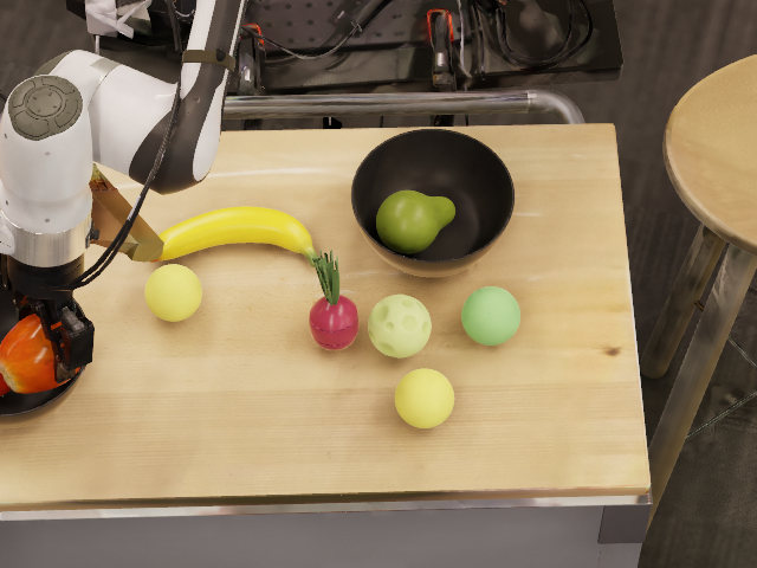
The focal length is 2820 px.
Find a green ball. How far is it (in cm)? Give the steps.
Pixel: (493, 307)
Opposite edges: (461, 315), (520, 315)
Size in the image = 520 − 461 = 59 px
Real size ≈ 6.0 cm
Distance from the camera = focal length × real size ÷ size in the image = 2820 × 6.0 ÷ 59 = 286.8 cm
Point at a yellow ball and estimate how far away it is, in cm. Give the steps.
Pixel: (424, 401)
Opposite edges: (424, 369), (424, 428)
Size in the image = 428 − 369 = 59 px
Real size ≈ 5.9 cm
Distance from the camera = focal length × real size ÷ size in the image = 2820 × 5.9 ÷ 59 = 282.0 cm
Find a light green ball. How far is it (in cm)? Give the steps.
Pixel: (395, 316)
Opposite edges: (399, 294), (399, 358)
Size in the image = 358 − 294 = 64 px
Real size ≈ 6.5 cm
Distance from the camera = focal length × real size ÷ size in the image = 2820 × 6.5 ÷ 64 = 286.4 cm
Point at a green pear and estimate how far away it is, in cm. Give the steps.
Pixel: (407, 223)
Opposite edges: (386, 245), (430, 196)
Size in the image = √((430 − 386)² + (245 − 196)²) = 66 px
Real size ≈ 6.9 cm
Distance from the camera = focal length × real size ÷ size in the image = 2820 × 6.9 ÷ 66 = 294.8 cm
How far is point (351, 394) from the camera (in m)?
2.881
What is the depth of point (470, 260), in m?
2.910
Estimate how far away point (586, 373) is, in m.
2.901
